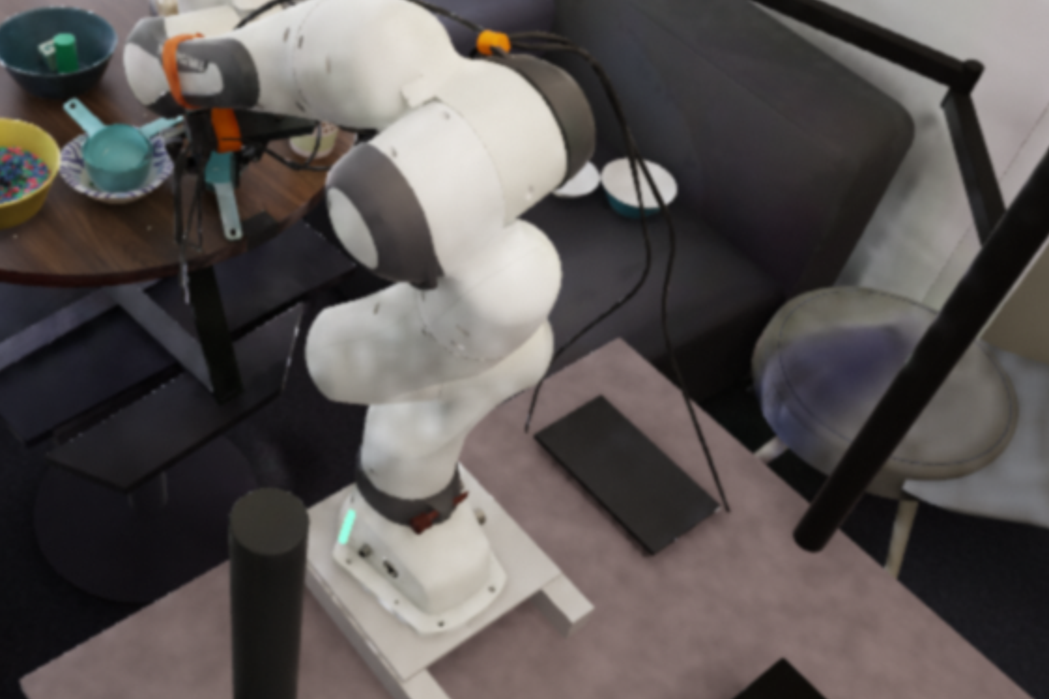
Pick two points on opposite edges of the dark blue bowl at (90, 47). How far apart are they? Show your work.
Physical size ≈ 17.0 cm
Edge pixels: (1, 23), (103, 74)
Size in the image = sqrt((103 - 1)^2 + (74 - 23)^2) = 114 px
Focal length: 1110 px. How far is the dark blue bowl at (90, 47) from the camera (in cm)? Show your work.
Depth = focal length * physical size / size in the image = 1110 * 17.0 / 114 = 165.5 cm
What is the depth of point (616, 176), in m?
2.655
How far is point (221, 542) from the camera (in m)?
2.350
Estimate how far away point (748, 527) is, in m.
1.499
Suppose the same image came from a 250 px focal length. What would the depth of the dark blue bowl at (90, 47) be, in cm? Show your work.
Depth = focal length * physical size / size in the image = 250 * 17.0 / 114 = 37.3 cm
